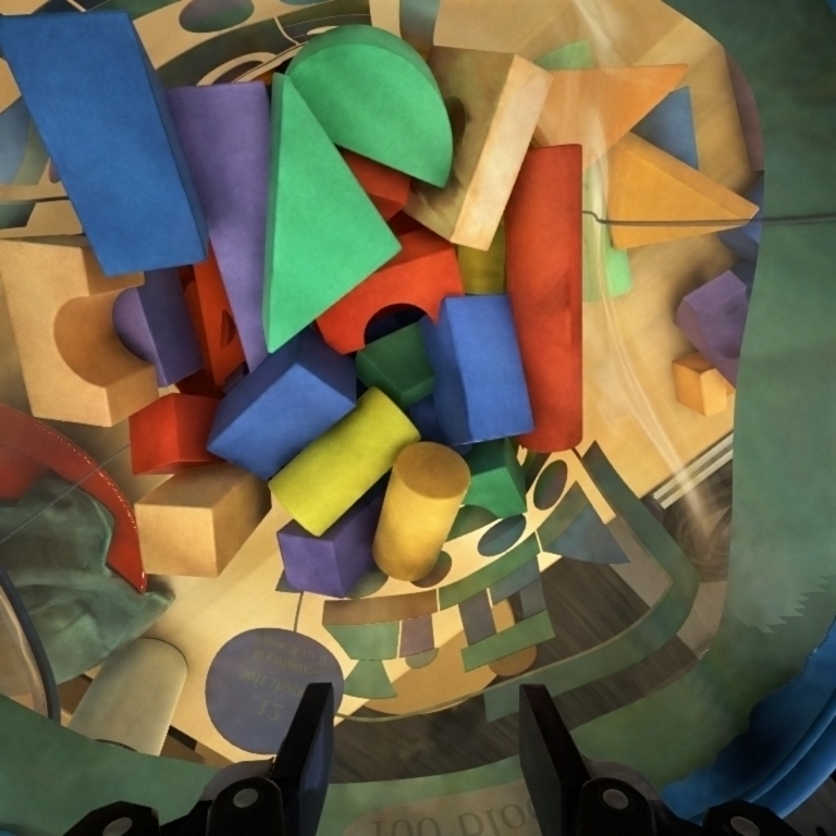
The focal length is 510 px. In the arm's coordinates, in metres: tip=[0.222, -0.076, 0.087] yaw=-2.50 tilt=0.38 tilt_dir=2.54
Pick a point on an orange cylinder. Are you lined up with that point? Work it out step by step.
Orange cylinder: at (437, 499)
Spot straight below the gripper: (387, 470)
Offset right in the picture ~ 0.020 m
Offset up in the picture ~ 0.001 m
Picture right, in the arm's axes = (cos(yaw), sin(yaw)) = (cos(-2.50), sin(-2.50)) = (-0.801, -0.598)
Picture up, in the arm's axes = (-sin(yaw), cos(yaw)) = (0.598, -0.801)
Move = offset right * picture right + offset up * picture up = 0.020 * (-0.801, -0.598) + 0.001 * (0.598, -0.801) = (-0.015, -0.013) m
Goal = tip + move = (0.222, -0.076) + (-0.015, -0.013) = (0.207, -0.089) m
Distance to move = sqrt((-0.015)**2 + (-0.013)**2) = 0.01985 m
Lined up (within 0.02 m)? 0.01985 < 0.02, so yes
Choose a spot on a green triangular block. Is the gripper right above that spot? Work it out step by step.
Green triangular block: at (323, 259)
Spot straight below the gripper: (387, 470)
Offset right in the picture ~ -0.025 m
Offset up in the picture ~ 0.106 m
Picture right, in the arm's axes = (cos(yaw), sin(yaw)) = (cos(-2.50), sin(-2.50)) = (-0.801, -0.598)
Picture up, in the arm's axes = (-sin(yaw), cos(yaw)) = (0.598, -0.801)
Move = offset right * picture right + offset up * picture up = -0.025 * (-0.801, -0.598) + 0.106 * (0.598, -0.801) = (0.083, -0.070) m
Goal = tip + move = (0.222, -0.076) + (0.083, -0.070) = (0.305, -0.146) m
Distance to move = sqrt(0.083**2 + (-0.070)**2) = 0.109 m
Lined up (within 0.02 m)? 0.109 >= 0.02, so no
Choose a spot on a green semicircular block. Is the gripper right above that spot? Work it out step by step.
Green semicircular block: at (361, 74)
Spot straight below the gripper: (387, 470)
Offset right in the picture ~ -0.007 m
Offset up in the picture ~ 0.175 m
Picture right, in the arm's axes = (cos(yaw), sin(yaw)) = (cos(-2.50), sin(-2.50)) = (-0.801, -0.598)
Picture up, in the arm's axes = (-sin(yaw), cos(yaw)) = (0.598, -0.801)
Move = offset right * picture right + offset up * picture up = -0.007 * (-0.801, -0.598) + 0.175 * (0.598, -0.801) = (0.110, -0.136) m
Goal = tip + move = (0.222, -0.076) + (0.110, -0.136) = (0.332, -0.212) m
Distance to move = sqrt(0.110**2 + (-0.136)**2) = 0.175 m
Lined up (within 0.02 m)? 0.175 >= 0.02, so no
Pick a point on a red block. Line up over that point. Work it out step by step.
Red block: at (546, 315)
Spot straight below the gripper: (387, 470)
Offset right in the picture ~ 0.079 m
Offset up in the picture ~ 0.078 m
Picture right, in the arm's axes = (cos(yaw), sin(yaw)) = (cos(-2.50), sin(-2.50)) = (-0.801, -0.598)
Picture up, in the arm's axes = (-sin(yaw), cos(yaw)) = (0.598, -0.801)
Move = offset right * picture right + offset up * picture up = 0.079 * (-0.801, -0.598) + 0.078 * (0.598, -0.801) = (-0.017, -0.110) m
Goal = tip + move = (0.222, -0.076) + (-0.017, -0.110) = (0.205, -0.186) m
Distance to move = sqrt((-0.017)**2 + (-0.110)**2) = 0.111 m
Lined up before the move (within 0.02 m)? 0.111 >= 0.02, so no
